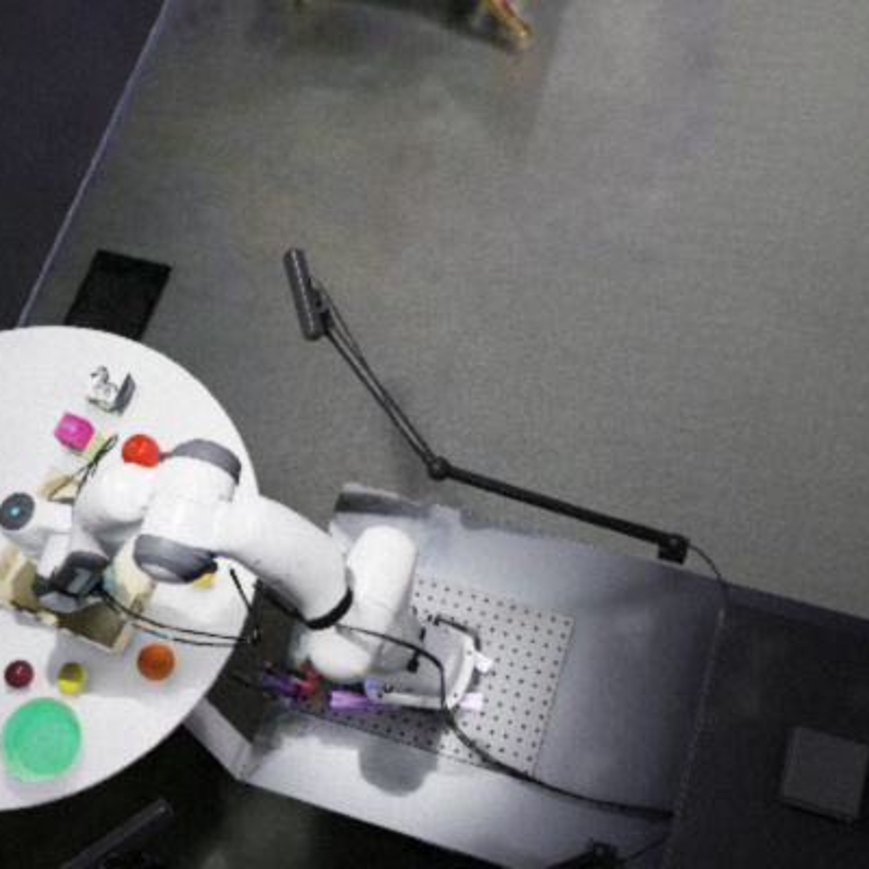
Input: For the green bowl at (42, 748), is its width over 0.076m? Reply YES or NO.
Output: YES
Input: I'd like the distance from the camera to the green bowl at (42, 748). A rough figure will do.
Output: 2.4m
